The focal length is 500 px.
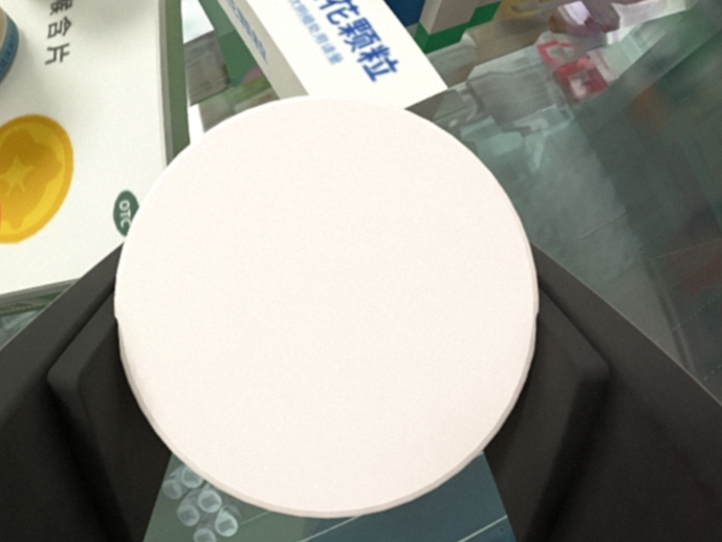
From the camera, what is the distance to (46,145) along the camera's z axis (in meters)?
0.129

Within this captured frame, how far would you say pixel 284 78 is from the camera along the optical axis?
155 mm

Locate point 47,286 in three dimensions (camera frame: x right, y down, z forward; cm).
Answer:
(-8.8, 0.3, 12.3)

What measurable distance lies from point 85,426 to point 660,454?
0.044 m

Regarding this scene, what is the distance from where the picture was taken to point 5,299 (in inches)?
4.92

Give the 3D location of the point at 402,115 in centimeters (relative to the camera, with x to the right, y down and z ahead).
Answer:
(0.4, -1.5, 4.7)

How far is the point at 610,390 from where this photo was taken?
0.037 m

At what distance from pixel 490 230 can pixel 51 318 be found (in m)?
0.042

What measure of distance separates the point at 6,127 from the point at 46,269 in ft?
0.171

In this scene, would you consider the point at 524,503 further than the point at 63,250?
No

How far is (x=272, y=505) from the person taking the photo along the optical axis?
0.135 ft

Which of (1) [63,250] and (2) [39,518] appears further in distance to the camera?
(1) [63,250]

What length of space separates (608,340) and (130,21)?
0.525ft

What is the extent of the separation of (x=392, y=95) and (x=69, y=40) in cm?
10.6

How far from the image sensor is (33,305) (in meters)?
0.150

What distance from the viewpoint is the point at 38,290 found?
0.407 feet

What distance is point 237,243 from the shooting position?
0.144 feet

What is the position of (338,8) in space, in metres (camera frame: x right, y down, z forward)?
(-0.005, -0.081, 0.142)

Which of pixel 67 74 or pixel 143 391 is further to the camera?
pixel 67 74

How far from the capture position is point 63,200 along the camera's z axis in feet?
0.415
